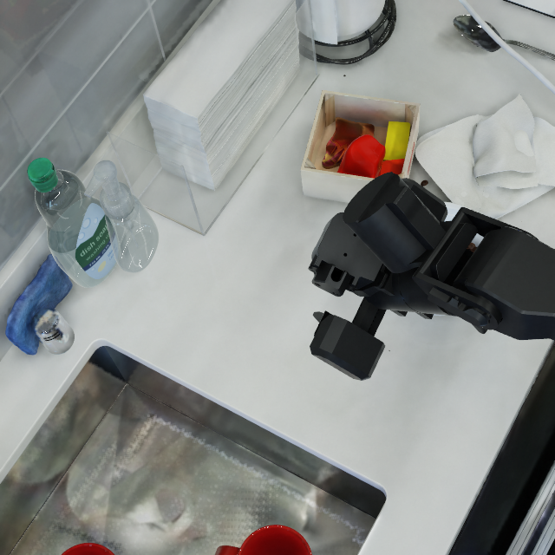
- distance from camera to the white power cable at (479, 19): 1.30 m.
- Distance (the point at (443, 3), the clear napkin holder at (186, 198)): 0.52 m.
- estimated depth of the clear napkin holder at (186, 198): 1.23 m.
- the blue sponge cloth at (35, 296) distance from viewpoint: 1.20 m.
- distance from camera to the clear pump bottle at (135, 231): 1.21 m.
